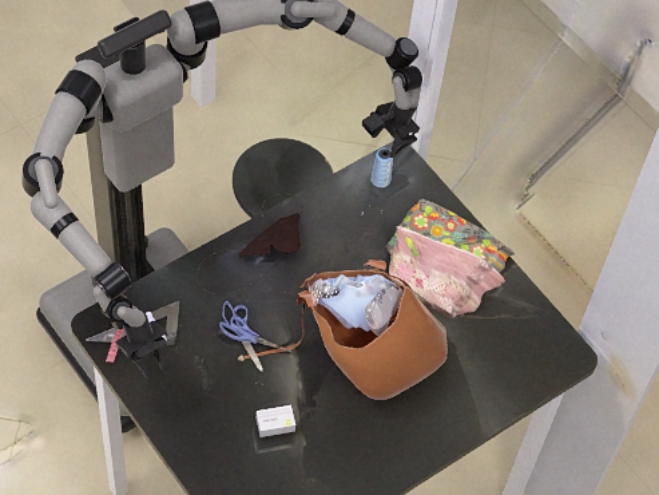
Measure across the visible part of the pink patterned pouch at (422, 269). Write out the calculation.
True span ≈ 24.0 cm
Edges: (390, 257), (483, 293)
Span in pixels = √((483 − 390)² + (293 − 257)²) = 100 px
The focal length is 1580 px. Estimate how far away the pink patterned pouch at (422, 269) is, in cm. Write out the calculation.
Distance from the camera = focal length × true span / span in pixels = 1580 × 24.0 / 100 = 379.2 cm
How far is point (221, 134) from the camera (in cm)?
521.2
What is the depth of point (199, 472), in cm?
356.7
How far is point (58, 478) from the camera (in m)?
4.56
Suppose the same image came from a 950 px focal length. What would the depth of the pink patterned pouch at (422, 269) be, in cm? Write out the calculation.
Distance from the camera = focal length × true span / span in pixels = 950 × 24.0 / 100 = 228.0 cm
